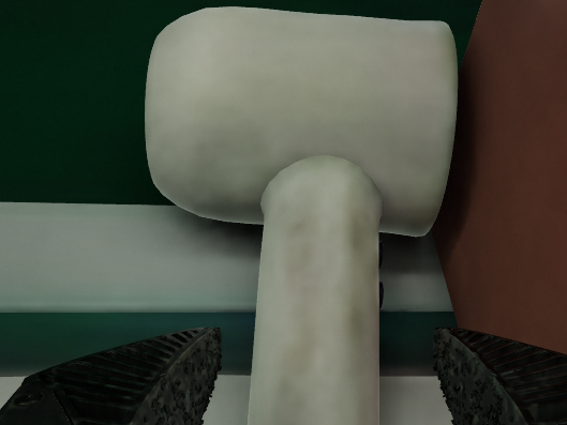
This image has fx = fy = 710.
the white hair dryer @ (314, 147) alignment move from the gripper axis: Left 0.4 cm; up 4.1 cm.
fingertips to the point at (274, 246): Left 1.6 cm; up 1.3 cm; forward 4.6 cm.
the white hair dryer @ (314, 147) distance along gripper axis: 6.5 cm.
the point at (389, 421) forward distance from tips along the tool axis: 4.5 cm.
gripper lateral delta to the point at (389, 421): Right 2.2 cm.
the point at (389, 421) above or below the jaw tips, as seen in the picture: Below.
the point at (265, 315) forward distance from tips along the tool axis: 3.0 cm.
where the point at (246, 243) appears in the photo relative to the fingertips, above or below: Above.
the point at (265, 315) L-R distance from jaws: Left 1.9 cm.
